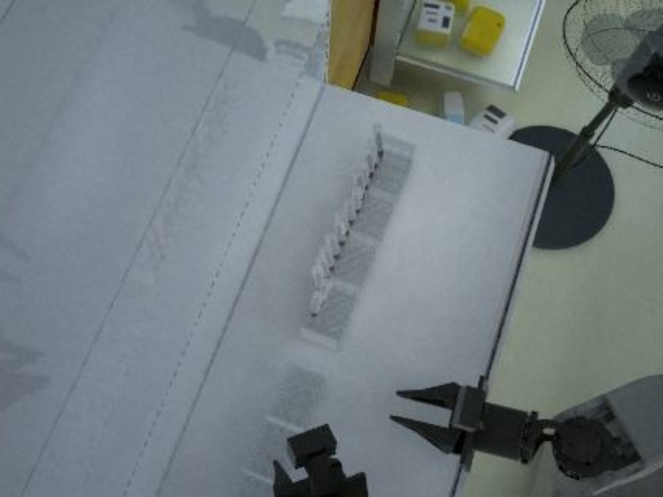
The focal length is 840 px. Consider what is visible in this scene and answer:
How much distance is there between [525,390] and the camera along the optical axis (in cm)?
226.1

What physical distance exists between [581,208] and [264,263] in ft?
4.91

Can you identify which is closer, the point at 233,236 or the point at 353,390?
the point at 233,236

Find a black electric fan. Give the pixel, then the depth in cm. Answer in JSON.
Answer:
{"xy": [586, 204], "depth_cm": 241.7}

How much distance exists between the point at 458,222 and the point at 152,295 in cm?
56.3

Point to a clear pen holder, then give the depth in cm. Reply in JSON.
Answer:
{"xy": [399, 166], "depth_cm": 121.0}

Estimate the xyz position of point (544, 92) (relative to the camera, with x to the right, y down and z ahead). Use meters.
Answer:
(0.658, -0.483, 2.579)

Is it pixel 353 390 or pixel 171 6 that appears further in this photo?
pixel 353 390

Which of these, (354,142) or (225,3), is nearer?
(225,3)

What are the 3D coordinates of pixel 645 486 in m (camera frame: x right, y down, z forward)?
(0.735, 0.559, 1.949)

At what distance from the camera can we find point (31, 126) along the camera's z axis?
0.42 meters

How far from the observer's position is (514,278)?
1.16m

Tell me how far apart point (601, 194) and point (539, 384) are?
1.955 ft

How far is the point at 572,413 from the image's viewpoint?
0.94 meters

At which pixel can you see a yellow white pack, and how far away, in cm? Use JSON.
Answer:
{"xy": [438, 24], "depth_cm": 233.5}

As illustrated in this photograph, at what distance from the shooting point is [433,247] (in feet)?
3.84

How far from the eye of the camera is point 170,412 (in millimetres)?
964

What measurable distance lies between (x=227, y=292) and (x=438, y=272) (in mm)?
296

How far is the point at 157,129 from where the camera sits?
60.4 centimetres

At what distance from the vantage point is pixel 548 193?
2413mm
